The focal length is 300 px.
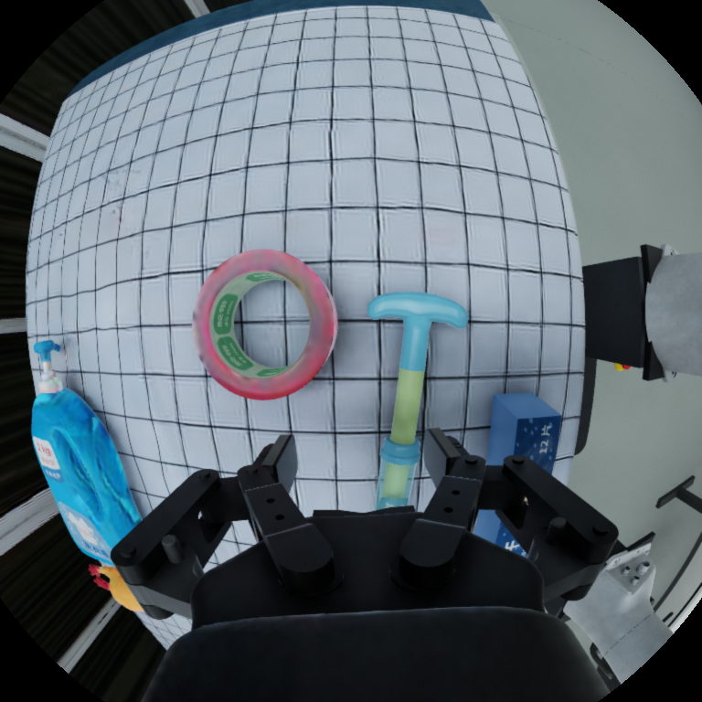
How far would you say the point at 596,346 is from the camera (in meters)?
0.331

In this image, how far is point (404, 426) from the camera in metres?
0.225

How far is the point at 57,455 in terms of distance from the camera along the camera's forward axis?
20.0 centimetres

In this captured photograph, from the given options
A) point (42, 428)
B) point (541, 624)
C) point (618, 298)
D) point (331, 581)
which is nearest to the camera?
point (541, 624)

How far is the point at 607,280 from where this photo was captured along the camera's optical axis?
294 mm

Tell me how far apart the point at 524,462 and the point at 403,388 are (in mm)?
134

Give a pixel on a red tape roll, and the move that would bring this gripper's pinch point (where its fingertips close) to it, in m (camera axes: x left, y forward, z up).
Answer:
[210,322], offset (0.108, 0.051, 0.072)

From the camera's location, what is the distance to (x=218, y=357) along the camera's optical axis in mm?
202

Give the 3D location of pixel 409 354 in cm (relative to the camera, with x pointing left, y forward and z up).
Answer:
(-4.4, 22.0, -0.2)

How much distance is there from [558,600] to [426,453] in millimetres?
562

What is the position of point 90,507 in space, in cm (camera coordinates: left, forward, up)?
(29.6, 20.8, -17.8)

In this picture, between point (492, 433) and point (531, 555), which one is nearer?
point (531, 555)

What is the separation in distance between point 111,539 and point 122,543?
0.995 ft

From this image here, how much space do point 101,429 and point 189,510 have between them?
0.933 ft

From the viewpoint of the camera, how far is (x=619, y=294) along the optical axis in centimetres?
27.5

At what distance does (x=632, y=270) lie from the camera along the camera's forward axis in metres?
0.244

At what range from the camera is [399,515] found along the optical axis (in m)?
0.076

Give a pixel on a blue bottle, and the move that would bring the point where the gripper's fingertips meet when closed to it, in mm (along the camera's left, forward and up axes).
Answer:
[94,460], offset (273, 64, -63)

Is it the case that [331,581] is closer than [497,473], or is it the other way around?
[331,581]
